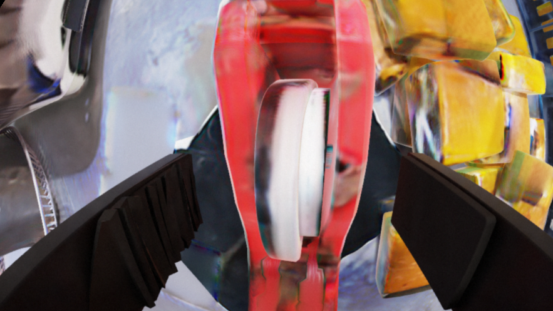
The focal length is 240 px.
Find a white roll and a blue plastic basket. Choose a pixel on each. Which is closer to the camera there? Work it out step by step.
White roll: at (288, 117), depth ≈ 8.0 cm
Blue plastic basket: at (549, 117), depth ≈ 16.4 cm
Compare the depths: 8.0 < 16.4
Closer: white roll
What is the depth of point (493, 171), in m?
0.156
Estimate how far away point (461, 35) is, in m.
0.097
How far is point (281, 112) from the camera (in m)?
0.081
